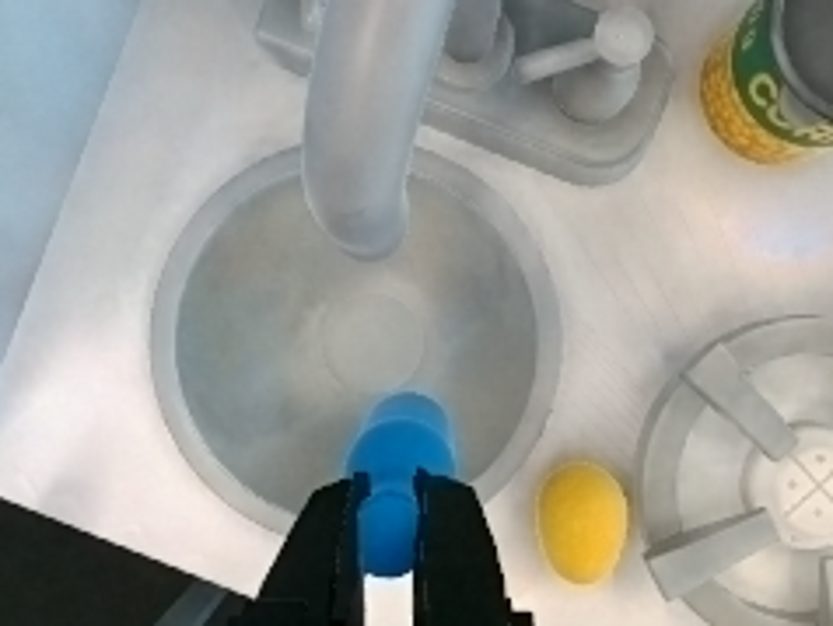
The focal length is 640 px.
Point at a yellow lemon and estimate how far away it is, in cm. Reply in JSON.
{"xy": [575, 508], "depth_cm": 22.0}
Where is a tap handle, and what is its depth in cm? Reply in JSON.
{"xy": [617, 50], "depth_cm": 19.1}
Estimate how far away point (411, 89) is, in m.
0.10
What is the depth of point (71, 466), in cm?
25.2
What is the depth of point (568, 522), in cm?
22.0
